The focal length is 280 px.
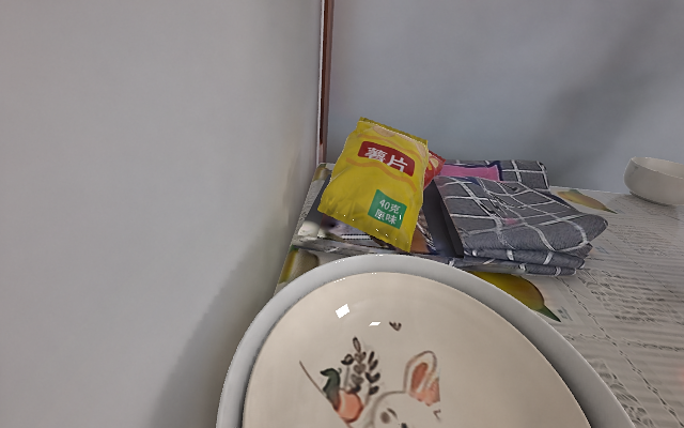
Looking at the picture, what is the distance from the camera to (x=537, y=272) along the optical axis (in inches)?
12.77

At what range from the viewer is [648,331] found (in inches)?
10.84

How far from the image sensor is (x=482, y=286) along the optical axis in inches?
8.38

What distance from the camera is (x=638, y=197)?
55.3 centimetres

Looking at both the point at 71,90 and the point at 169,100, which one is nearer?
the point at 71,90

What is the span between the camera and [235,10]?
17.9 cm

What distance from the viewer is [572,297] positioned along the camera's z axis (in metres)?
0.306

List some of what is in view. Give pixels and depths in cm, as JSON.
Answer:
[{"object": "large white bowl", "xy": [553, 348], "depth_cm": 17.8}, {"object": "yellow chip bag", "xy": [386, 193], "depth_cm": 31.4}]

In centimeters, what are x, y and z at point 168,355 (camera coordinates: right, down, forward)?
(-9.0, 7.3, 14.6)

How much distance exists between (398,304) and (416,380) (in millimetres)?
54

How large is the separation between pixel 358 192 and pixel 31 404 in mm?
270

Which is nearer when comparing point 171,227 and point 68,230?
point 68,230

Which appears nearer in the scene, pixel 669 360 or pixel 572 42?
pixel 669 360

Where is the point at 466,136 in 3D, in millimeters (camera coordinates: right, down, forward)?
(294, -183, 666)

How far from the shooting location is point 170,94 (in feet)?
0.414

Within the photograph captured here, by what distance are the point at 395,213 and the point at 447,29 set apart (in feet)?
1.532

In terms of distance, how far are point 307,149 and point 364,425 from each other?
414mm

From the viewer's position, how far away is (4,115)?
0.068 meters
